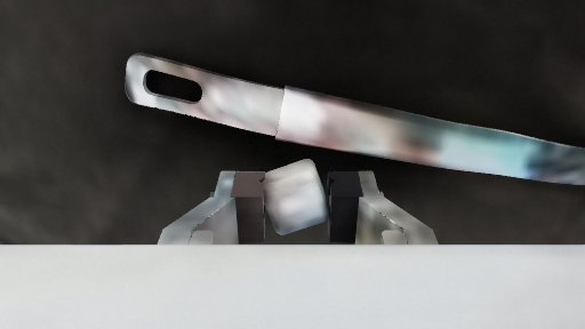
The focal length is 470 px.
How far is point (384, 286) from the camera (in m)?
0.096
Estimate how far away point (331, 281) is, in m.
0.097
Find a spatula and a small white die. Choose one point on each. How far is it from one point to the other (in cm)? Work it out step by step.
Spatula: at (405, 144), depth ≈ 17.5 cm
Small white die: at (297, 187), depth ≈ 14.2 cm
Difference in the image plane ≈ 4.3 cm
Depth difference = 17.5 - 14.2 = 3.3 cm
Total distance = √(difference in the image plane² + depth difference²) = √(4.3² + 3.3²) = 5.4 cm
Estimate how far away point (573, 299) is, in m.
0.093
